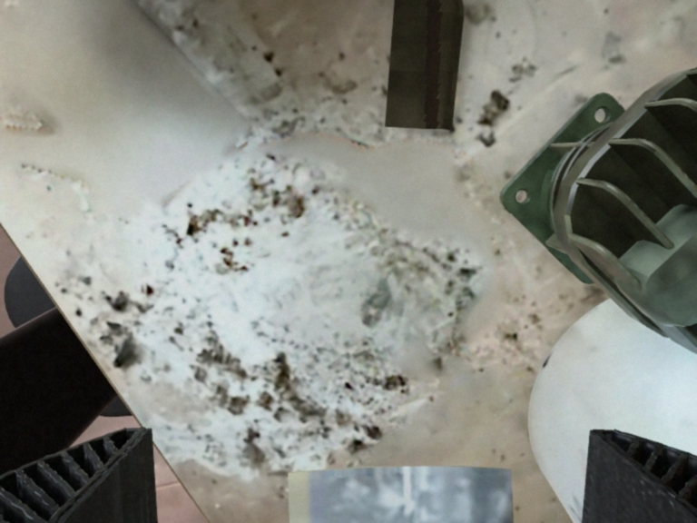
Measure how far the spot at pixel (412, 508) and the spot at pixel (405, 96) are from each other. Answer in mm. approx. 203 mm
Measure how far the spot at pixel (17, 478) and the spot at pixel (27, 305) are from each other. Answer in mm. approx. 979 mm
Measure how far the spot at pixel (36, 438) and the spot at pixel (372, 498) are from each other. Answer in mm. approx. 498 mm
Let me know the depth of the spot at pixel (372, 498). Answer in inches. approx. 6.4 in
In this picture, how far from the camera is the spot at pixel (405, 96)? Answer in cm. approx. 26.2 cm
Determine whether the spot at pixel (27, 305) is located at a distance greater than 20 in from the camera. yes
